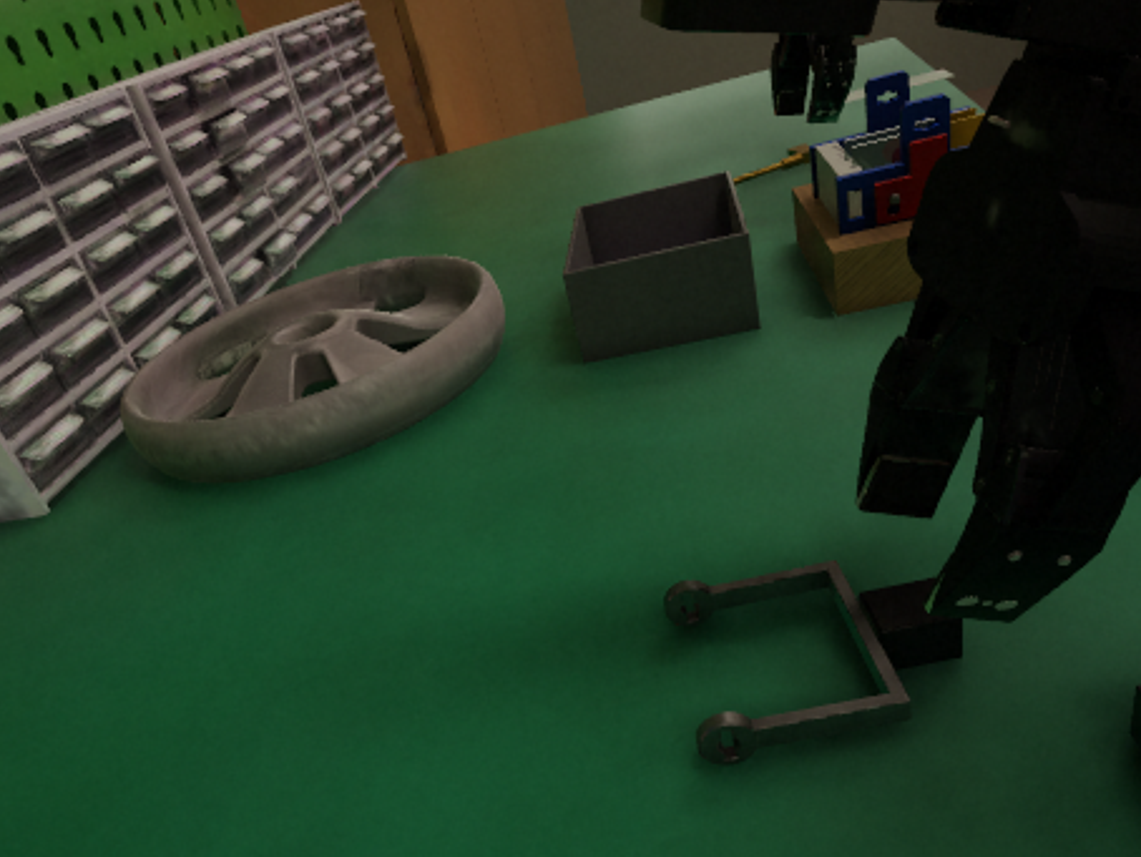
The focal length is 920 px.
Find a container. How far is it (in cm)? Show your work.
Pixel: (707, 290)
Opposite edges: (565, 285), (751, 248)
Apparent size = sqrt((751 - 565)^2 + (285 - 248)^2) = 190 px
Physical size: about 11.3 cm
Depth = focal length * physical size / apparent size = 920 * 11.3 / 190 = 54.7 cm
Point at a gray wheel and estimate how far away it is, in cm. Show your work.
Pixel: (338, 320)
Opposite edges: (127, 434), (505, 308)
Apparent size = sqrt((505 - 127)^2 + (434 - 308)^2) = 398 px
Physical size: about 26.9 cm
Depth = focal length * physical size / apparent size = 920 * 26.9 / 398 = 62.2 cm
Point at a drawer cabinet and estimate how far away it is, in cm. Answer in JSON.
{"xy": [33, 282], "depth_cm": 65.7}
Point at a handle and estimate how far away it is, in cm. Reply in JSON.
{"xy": [875, 627], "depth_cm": 31.5}
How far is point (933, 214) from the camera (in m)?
0.28
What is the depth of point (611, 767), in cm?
32.0
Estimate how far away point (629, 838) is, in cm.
29.4
